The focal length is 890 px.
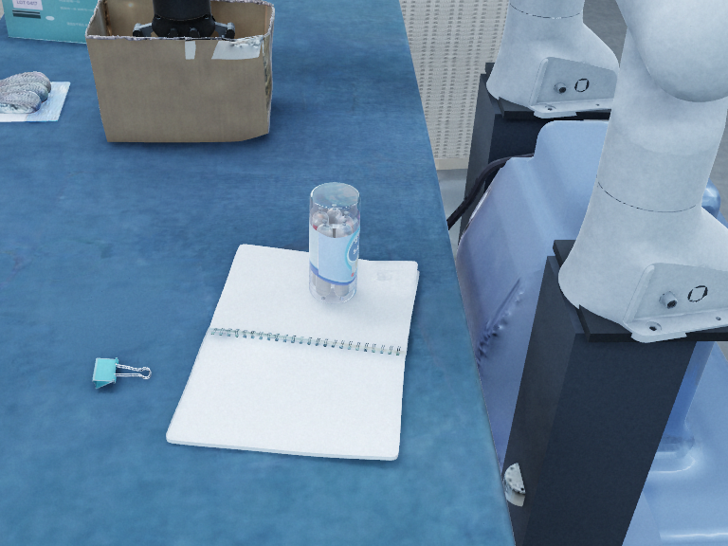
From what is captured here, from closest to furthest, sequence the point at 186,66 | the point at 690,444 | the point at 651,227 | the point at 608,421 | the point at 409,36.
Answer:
1. the point at 651,227
2. the point at 608,421
3. the point at 186,66
4. the point at 690,444
5. the point at 409,36

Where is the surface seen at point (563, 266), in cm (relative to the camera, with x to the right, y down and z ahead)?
(23.0, -0.7, 102.2)

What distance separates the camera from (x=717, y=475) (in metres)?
1.376

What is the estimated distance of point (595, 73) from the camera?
1.337 m

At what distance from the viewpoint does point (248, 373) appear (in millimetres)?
886

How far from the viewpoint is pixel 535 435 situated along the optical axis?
1.129 m

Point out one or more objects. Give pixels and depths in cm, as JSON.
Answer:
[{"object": "teal binder clip", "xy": [105, 377], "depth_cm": 86.2}, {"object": "clear plastic jar", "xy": [329, 259], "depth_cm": 92.0}, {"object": "blister pack", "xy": [12, 104], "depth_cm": 127.0}, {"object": "white open spiral notebook", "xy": [282, 392], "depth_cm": 86.6}]

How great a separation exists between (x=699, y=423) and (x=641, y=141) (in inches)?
30.14

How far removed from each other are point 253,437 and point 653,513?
29.61 inches

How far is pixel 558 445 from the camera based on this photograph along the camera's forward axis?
107.3 cm

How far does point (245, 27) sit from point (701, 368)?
2.719ft

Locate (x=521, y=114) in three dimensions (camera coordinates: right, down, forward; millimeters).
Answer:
(238, -240, 1340)

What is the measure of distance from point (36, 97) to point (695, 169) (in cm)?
91.0

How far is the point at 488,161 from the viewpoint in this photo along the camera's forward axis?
1.406 meters

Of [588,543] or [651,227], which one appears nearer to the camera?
[651,227]

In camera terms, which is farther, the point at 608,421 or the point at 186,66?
the point at 186,66

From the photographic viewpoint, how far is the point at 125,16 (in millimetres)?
1255

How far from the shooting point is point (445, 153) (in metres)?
2.539
